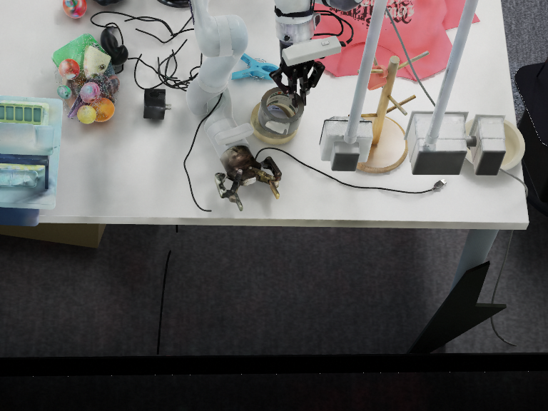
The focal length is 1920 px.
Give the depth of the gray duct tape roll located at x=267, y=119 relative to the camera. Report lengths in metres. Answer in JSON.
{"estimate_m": 4.45}

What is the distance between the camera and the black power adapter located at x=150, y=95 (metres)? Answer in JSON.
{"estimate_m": 4.51}

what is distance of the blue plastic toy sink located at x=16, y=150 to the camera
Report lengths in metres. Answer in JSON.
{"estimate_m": 4.10}

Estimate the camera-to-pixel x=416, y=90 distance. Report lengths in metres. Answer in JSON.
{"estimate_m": 4.66}

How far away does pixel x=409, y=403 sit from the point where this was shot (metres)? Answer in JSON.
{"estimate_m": 5.04}

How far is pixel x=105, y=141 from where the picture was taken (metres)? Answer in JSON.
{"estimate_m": 4.50}

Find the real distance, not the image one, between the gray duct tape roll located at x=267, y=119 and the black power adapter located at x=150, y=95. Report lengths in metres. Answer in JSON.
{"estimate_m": 0.29}

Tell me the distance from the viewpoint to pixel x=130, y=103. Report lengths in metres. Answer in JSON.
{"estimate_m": 4.56}

